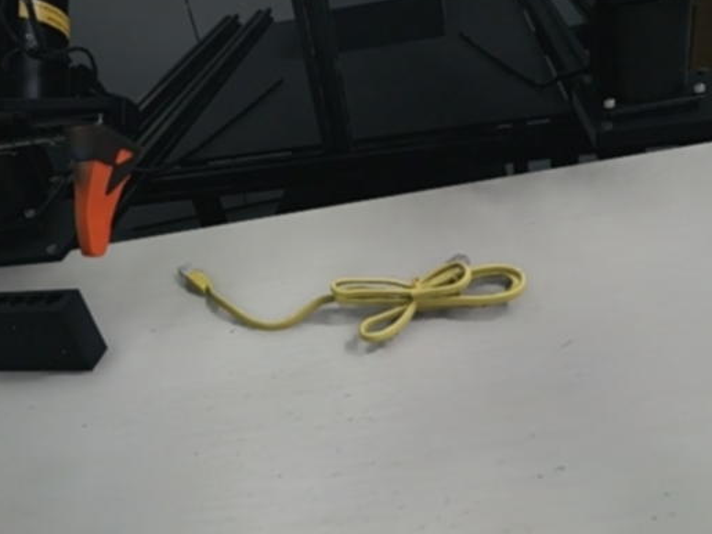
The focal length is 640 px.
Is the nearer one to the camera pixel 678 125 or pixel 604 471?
pixel 604 471

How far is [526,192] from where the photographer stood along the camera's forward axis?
0.518m

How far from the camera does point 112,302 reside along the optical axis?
0.487m

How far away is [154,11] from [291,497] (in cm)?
180.5

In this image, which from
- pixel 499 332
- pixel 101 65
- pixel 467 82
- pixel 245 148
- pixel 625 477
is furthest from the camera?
pixel 101 65

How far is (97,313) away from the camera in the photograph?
0.478 metres

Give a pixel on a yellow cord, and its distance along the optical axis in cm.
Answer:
(430, 295), 40.1 cm

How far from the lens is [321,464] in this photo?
32.8cm

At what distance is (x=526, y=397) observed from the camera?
34.3cm

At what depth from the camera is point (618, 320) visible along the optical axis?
1.247 ft

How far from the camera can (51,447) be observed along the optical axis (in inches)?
14.50

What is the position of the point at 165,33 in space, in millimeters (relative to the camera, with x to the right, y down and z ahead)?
(-562, -686, 1844)

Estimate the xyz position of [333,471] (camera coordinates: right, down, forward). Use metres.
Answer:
(-0.011, 0.103, 0.323)

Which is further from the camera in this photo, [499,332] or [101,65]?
[101,65]

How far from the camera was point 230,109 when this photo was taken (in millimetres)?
896

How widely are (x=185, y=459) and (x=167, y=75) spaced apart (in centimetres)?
82.7

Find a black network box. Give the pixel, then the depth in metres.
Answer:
[25,331], 0.408 metres

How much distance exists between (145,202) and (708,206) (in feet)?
1.937

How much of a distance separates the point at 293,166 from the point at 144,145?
206mm
